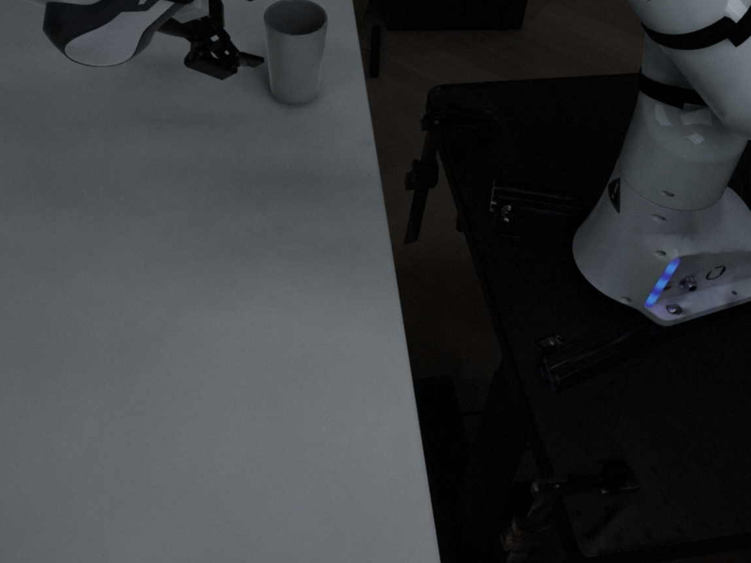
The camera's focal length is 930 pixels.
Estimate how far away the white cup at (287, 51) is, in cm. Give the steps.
Physical size ≈ 7.7 cm
Endpoints: (266, 51), (323, 51)
Size in pixels = 323 − 266 = 57 px
Depth = focal length × physical size ÷ size in pixels = 930 × 7.7 ÷ 57 = 125.6 cm
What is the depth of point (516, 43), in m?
2.67
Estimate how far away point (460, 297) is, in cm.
200.6
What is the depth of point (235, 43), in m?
1.40
